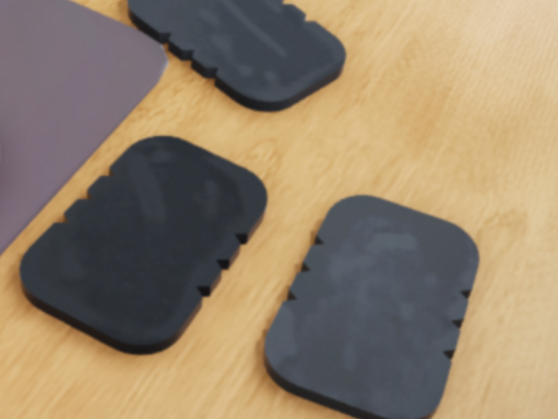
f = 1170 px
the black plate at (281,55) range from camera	416mm
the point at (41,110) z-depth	386mm
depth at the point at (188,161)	375mm
